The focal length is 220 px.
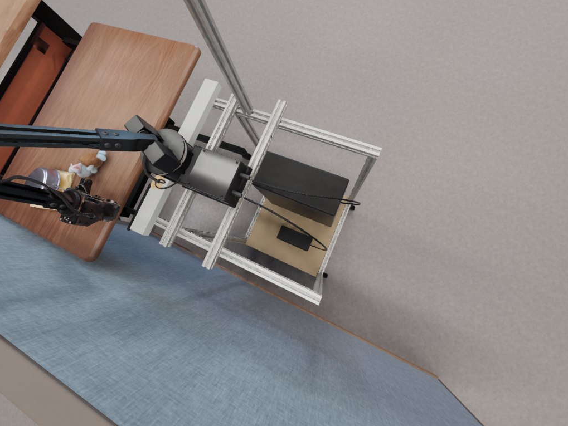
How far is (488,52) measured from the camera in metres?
1.13

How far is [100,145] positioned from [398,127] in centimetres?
121.0

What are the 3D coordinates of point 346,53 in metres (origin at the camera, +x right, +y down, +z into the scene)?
(0.353, -0.891, 1.252)

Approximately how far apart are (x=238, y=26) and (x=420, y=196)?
1.47 metres

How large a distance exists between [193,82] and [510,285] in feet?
6.28

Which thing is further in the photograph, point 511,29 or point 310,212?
point 511,29

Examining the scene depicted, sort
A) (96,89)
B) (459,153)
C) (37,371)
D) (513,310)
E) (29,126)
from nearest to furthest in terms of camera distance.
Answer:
1. (37,371)
2. (29,126)
3. (96,89)
4. (513,310)
5. (459,153)

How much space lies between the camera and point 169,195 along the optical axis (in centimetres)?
125.7

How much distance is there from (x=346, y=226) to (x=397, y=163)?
0.40 metres

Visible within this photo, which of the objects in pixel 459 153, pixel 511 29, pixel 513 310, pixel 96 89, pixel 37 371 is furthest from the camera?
pixel 511 29

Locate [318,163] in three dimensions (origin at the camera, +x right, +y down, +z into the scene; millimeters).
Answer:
(180, -252, 1159)

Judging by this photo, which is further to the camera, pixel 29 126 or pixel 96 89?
pixel 96 89

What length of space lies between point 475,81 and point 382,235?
0.91 m

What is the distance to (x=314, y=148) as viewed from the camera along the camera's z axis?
1.18 meters

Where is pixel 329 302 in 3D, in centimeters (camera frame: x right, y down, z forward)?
(21.1, 41.0, 103.0)

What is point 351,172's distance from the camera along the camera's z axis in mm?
1124

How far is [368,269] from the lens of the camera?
3.381 feet

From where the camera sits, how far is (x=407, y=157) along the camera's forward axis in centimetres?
109.6

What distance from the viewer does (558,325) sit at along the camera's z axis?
0.89m

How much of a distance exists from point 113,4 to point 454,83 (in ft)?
7.53

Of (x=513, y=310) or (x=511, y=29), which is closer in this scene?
(x=513, y=310)

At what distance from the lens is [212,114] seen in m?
1.31

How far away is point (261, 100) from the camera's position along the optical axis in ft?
4.20
